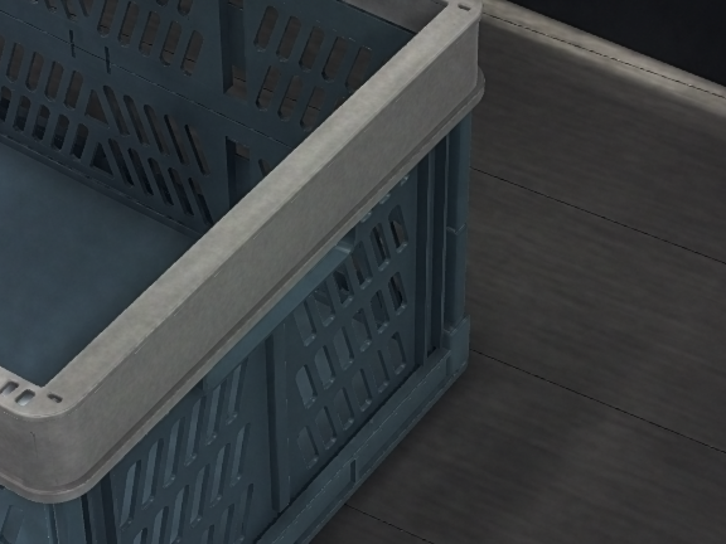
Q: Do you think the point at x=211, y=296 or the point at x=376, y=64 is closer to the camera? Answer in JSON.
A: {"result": "point at x=211, y=296"}
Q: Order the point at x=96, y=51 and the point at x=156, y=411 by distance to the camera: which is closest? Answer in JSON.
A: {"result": "point at x=156, y=411"}
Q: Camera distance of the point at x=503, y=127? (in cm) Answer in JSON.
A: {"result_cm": 90.9}
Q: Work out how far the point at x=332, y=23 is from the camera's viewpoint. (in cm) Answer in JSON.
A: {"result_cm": 75.6}
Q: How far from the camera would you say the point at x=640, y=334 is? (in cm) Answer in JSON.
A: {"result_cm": 83.8}
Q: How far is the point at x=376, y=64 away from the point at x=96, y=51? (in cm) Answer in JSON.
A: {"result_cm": 12.0}
